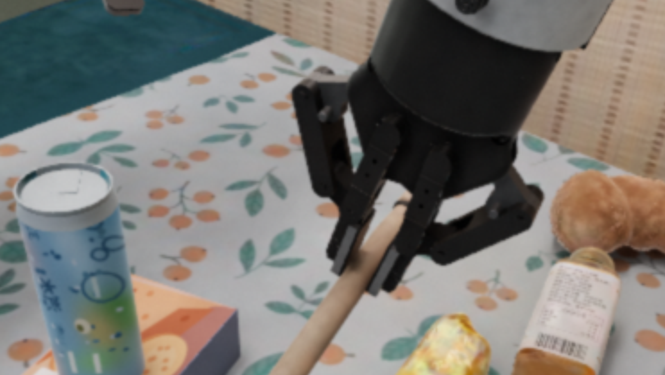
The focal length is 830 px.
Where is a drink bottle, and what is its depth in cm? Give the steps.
Location: (544, 370)
Edge pixels: (528, 325), (605, 349)
Span in pixels = √((605 - 528)² + (349 - 325)²) = 81 px
Real span ≈ 5.7 cm
Distance from the camera = focal length × real span / span in pixels = 830 × 5.7 / 81 = 58.4 cm
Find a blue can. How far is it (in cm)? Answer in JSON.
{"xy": [90, 329], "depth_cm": 48.8}
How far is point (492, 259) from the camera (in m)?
0.766
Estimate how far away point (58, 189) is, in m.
0.456
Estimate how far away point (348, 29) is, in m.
1.183
